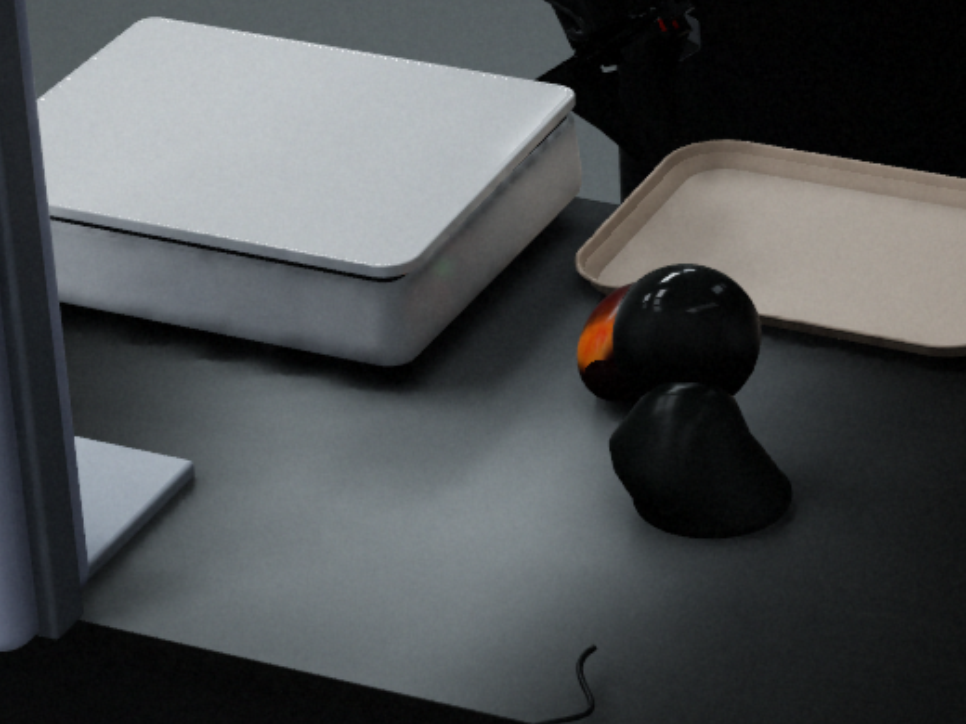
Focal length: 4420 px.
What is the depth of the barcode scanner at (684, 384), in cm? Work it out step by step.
Actual size: about 18.1 cm
Edge pixels: (662, 267), (713, 537)
Size in the image = sqrt((713 - 662)^2 + (537 - 267)^2) = 275 px
Distance from the camera = focal length * actual size / size in the image = 4420 * 18.1 / 275 = 290.9 cm
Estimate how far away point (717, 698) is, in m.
2.754
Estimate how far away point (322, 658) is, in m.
2.810
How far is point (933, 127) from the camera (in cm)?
384.1
